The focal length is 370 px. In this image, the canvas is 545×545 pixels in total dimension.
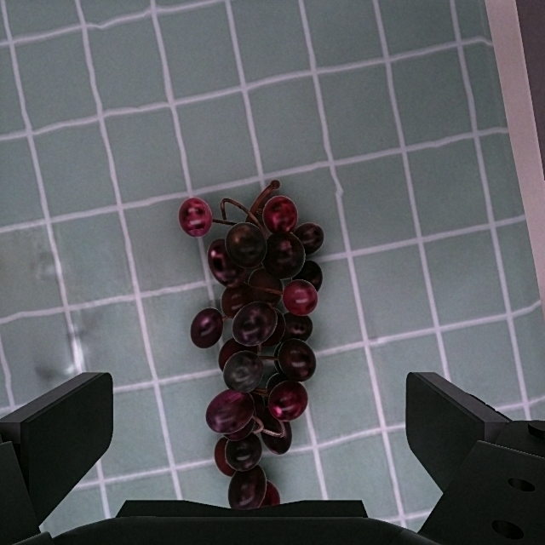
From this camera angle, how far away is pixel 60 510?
0.199 m

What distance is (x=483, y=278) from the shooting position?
0.197m

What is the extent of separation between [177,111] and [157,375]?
14.0 cm

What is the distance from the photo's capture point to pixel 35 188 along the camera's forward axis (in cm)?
19.8

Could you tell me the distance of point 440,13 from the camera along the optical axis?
195 mm

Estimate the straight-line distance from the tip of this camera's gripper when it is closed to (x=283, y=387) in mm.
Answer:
58

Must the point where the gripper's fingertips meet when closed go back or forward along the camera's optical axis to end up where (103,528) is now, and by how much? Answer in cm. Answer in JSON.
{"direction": "back", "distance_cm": 7.2}

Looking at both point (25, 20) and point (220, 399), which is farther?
point (25, 20)

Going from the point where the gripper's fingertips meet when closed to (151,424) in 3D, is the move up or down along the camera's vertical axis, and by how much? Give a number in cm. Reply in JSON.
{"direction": "down", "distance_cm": 4.3}

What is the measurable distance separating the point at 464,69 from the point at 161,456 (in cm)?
26.0

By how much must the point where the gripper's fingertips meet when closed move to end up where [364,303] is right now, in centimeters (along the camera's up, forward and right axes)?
(2.2, 8.3, 5.2)

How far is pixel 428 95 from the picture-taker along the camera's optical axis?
0.196 m

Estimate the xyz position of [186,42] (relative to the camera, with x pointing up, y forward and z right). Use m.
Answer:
(0.121, 0.196, -0.045)

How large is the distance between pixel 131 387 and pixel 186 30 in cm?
19.1

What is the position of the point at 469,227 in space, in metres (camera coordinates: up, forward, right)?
(0.024, 0.196, 0.104)

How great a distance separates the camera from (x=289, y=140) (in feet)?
0.641

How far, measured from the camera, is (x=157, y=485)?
20.0cm

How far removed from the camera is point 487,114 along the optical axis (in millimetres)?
196

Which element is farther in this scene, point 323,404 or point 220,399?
point 323,404

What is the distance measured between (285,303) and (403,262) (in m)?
0.075

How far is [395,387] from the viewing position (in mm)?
198

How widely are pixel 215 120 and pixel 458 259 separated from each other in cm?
14.8

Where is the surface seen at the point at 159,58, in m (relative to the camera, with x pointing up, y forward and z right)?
(0.113, 0.196, -0.059)

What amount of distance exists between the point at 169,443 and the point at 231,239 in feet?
0.384
